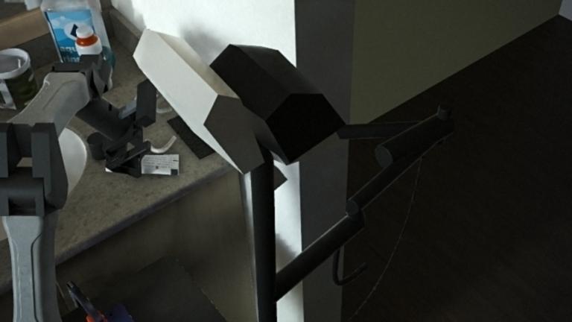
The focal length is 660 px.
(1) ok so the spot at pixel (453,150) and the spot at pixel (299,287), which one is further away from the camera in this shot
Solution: spot at pixel (453,150)
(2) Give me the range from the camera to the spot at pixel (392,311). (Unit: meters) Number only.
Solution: 2.06
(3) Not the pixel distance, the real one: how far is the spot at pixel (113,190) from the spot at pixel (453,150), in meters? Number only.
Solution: 1.59
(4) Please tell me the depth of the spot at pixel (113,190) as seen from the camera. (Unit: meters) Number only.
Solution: 1.31
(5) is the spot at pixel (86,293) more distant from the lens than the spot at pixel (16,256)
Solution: Yes.
